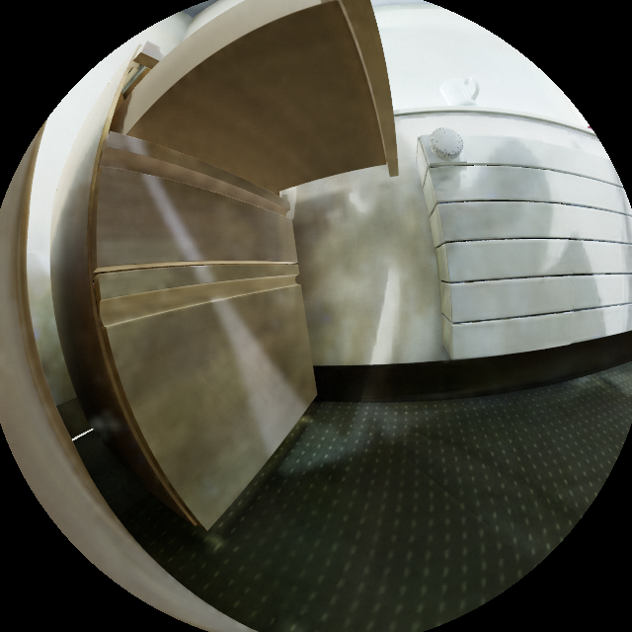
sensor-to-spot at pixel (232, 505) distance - 279 millimetres
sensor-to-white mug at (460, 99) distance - 315 millimetres
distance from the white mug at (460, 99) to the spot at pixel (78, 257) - 810 millimetres
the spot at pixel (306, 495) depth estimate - 302 millimetres
